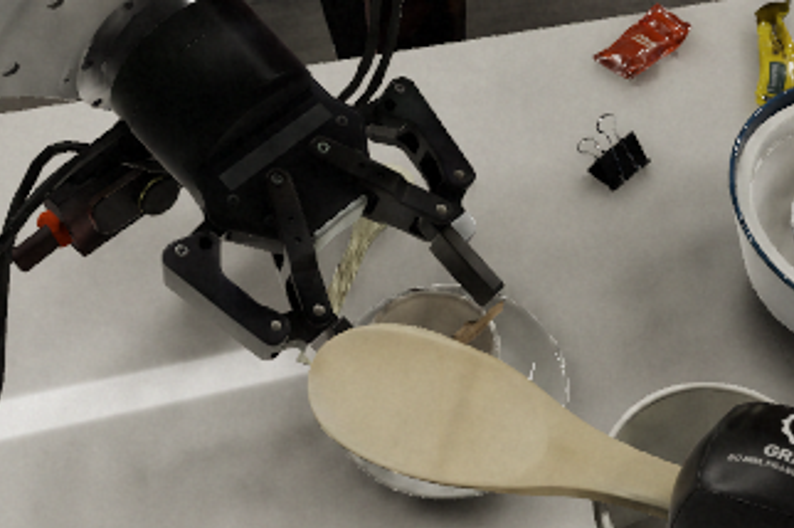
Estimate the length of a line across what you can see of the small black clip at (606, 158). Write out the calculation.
Real size ~ 3.5 cm
Edge pixels: (593, 174), (632, 130)
Apparent size = sqrt((632 - 593)**2 + (174 - 130)**2) = 59 px
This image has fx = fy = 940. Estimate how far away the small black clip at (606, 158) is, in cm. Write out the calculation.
Depth = focal length * real size / apparent size = 940 * 3.5 / 59 = 55.8 cm
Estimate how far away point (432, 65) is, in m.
0.61
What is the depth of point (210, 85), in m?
0.37
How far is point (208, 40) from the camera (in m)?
0.38
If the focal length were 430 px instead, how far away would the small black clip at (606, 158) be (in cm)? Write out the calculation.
Depth = focal length * real size / apparent size = 430 * 3.5 / 59 = 25.5 cm
